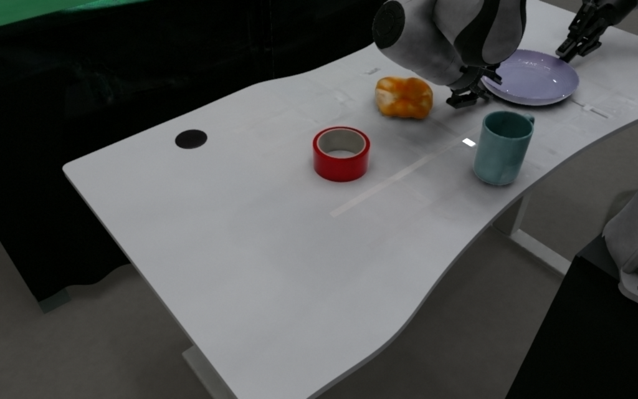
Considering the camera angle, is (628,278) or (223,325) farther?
(223,325)

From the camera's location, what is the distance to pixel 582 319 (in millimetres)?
675

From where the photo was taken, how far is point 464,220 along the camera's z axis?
81.7cm

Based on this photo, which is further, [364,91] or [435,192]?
[364,91]

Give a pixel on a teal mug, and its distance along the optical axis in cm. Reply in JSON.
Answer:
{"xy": [506, 143], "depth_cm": 80.8}

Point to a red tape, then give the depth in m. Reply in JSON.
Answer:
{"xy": [336, 136], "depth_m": 0.922}

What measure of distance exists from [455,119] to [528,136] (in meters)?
0.221

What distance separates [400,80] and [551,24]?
0.535m

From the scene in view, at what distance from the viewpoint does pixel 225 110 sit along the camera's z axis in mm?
1039

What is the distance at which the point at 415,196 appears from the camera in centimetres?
85.7

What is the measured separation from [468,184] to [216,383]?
33.00 inches

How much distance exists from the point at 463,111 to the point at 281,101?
356 millimetres

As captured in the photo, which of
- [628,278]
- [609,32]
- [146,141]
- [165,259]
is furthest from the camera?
[609,32]

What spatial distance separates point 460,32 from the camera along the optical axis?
0.746 meters

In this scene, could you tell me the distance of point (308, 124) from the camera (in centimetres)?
100.3

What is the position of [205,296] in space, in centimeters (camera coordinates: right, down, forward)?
(-15.1, 13.0, 71.5)

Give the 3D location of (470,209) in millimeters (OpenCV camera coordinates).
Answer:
(237, 16, 834)

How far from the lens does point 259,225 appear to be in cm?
81.0

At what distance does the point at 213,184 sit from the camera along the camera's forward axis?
2.889 feet
